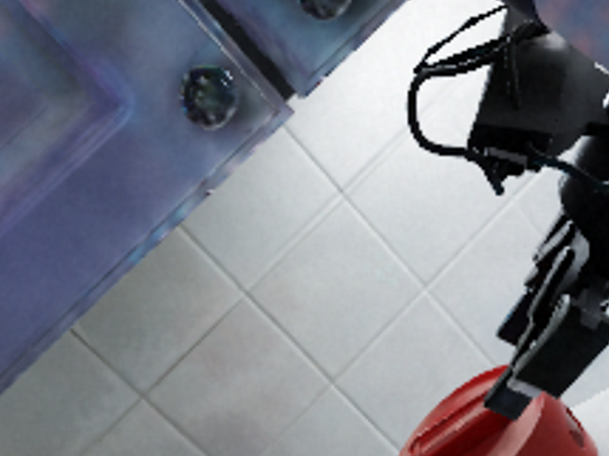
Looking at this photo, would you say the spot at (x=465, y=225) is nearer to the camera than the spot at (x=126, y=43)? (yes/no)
No.
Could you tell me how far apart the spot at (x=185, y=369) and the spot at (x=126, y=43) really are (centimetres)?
40.4
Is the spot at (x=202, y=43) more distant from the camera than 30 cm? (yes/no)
Yes.
